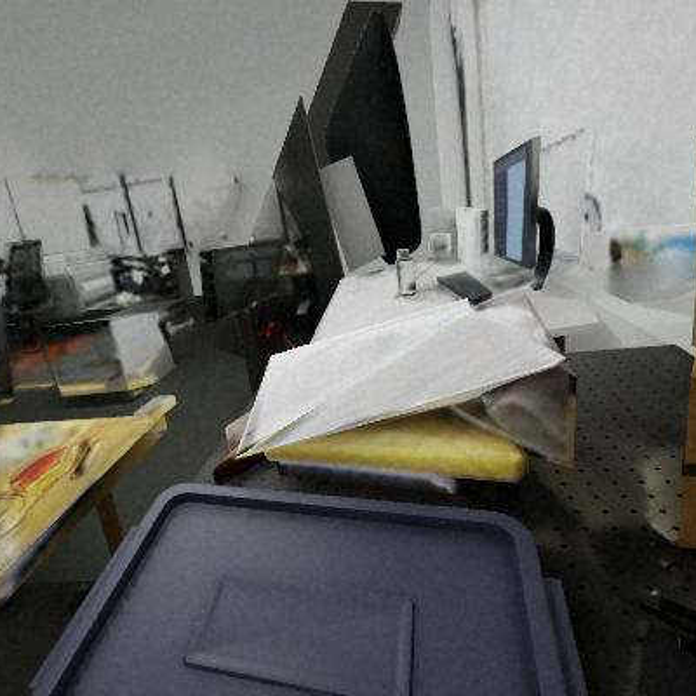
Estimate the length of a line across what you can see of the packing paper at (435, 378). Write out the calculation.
Actual span ≈ 33.8 cm
Edges: (264, 374), (575, 382)
Span in the image = √((575 - 264)² + (382 - 374)²) = 311 px
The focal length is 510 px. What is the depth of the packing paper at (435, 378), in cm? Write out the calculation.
Depth = focal length × actual span / span in the image = 510 × 33.8 / 311 = 55.4 cm
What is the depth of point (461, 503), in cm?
54.5
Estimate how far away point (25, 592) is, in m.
1.769
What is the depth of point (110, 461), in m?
0.902
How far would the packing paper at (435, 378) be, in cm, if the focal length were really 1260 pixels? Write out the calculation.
Depth = focal length × actual span / span in the image = 1260 × 33.8 / 311 = 136.9 cm
